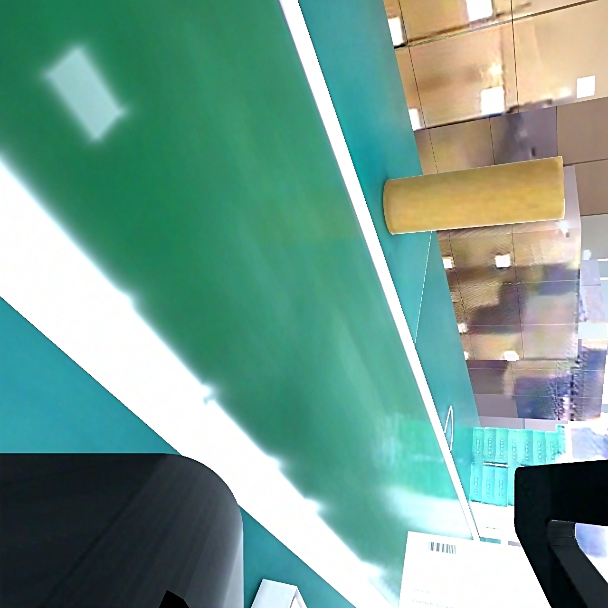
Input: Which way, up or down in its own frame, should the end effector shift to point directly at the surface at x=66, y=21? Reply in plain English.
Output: To aim directly at the surface at x=66, y=21, the end effector must shift, in its own frame, up.
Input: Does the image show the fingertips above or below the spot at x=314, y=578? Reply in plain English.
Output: The fingertips appear above the spot at x=314, y=578 in the image.
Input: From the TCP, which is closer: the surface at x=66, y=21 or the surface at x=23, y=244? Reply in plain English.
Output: Of the surface at x=23, y=244 and the surface at x=66, y=21, the fingertips are closer to the surface at x=23, y=244.
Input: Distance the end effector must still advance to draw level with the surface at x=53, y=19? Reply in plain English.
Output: The forward offset of the surface at x=53, y=19 from the gripper's fingertips along the approach axis is 16.6 cm.
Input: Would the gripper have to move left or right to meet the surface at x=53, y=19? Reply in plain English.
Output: In this image, the surface at x=53, y=19 sits on the gripper's left.
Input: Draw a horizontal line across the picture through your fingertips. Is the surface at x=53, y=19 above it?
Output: Yes.
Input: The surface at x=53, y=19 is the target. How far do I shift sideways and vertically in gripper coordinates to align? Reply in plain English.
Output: The alignment correction needed for the surface at x=53, y=19 in the tool frame is 13.1 cm to the left and 19.0 cm up.
